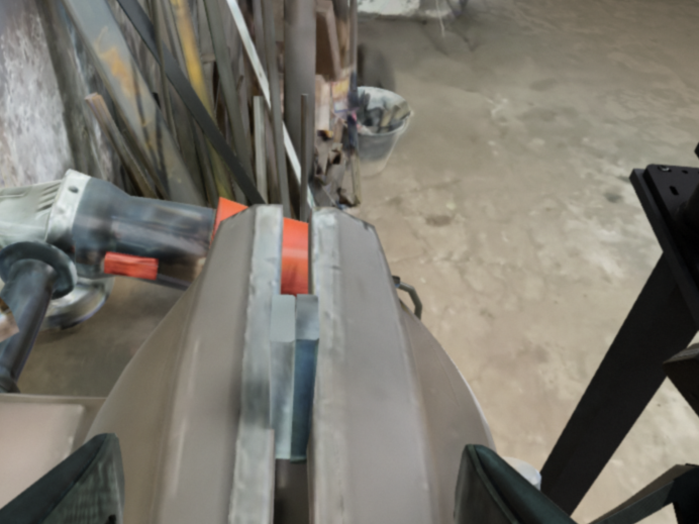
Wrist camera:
Q1. Looking at the image, how far left or right of the fingertips is pixel 507,458 (centimetres)? Answer in JSON. Use signs: + is left.
A1. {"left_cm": -10.9}

Q2. is it lined up with pixel 290,317 within 0.93cm or not
Answer in JSON.
A2. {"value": false}

Q3. what's the forward distance to pixel 290,317 from the fingertips along the tool axis
Use centimetres. Answer in JSON.
A3. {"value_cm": 8.2}

